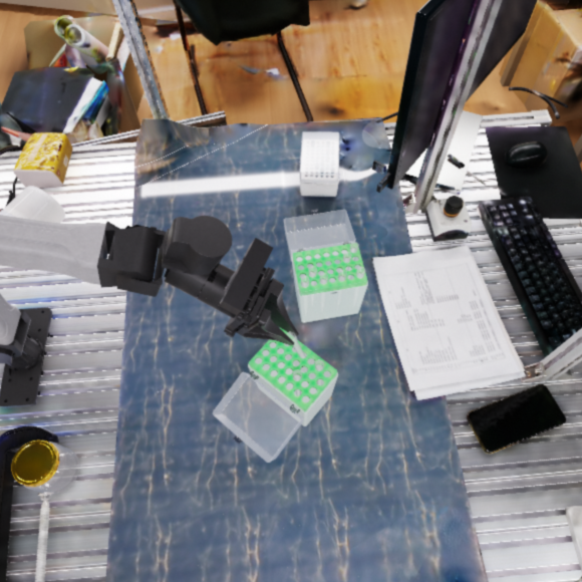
distance between the stop switch box at column 452, row 227 and the white printed papers at column 448, row 300:
15.5 centimeters
farther one between the stop switch box at column 452, row 227 and the pipette tip holder at column 255, row 404:
The stop switch box
the white printed papers at column 448, row 300 camera range:
100.8 centimeters
camera range to the black keyboard at column 505, row 218:
107.6 centimeters
larger camera distance pixel column 90, row 280 or the black phone at column 526, row 407:
The black phone at column 526, row 407
measured depth of the pipette tip box at column 325, row 238:
99.4 centimeters
